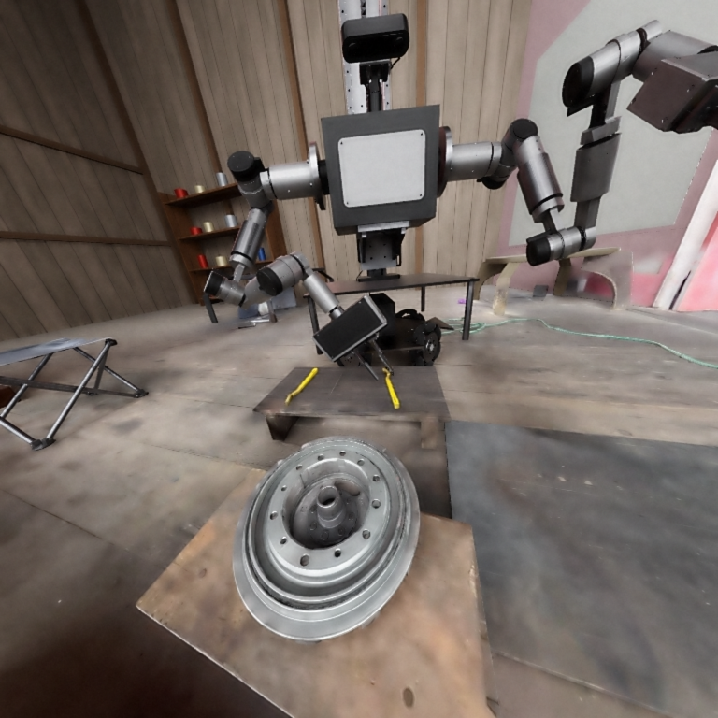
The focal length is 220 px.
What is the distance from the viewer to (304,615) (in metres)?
0.176

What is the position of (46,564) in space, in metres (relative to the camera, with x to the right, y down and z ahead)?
(-0.492, 0.323, 0.342)

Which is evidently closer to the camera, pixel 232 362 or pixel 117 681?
pixel 117 681

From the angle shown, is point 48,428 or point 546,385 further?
point 48,428

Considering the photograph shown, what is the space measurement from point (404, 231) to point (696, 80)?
47.3 cm

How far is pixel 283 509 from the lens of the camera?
252mm

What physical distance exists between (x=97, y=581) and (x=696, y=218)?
234.3cm

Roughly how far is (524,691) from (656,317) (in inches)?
67.04

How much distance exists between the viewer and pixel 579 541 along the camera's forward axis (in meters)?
0.299

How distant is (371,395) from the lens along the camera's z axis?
1.741ft

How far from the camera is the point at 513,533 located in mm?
315

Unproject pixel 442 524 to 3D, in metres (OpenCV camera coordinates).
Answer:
(0.102, 0.201, 0.264)

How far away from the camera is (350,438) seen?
0.338m

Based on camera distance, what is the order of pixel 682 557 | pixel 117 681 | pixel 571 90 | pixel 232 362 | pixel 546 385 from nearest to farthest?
1. pixel 117 681
2. pixel 682 557
3. pixel 571 90
4. pixel 546 385
5. pixel 232 362

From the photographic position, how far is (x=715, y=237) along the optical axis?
0.989 meters

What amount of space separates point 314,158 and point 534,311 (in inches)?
60.20

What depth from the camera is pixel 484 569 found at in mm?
282
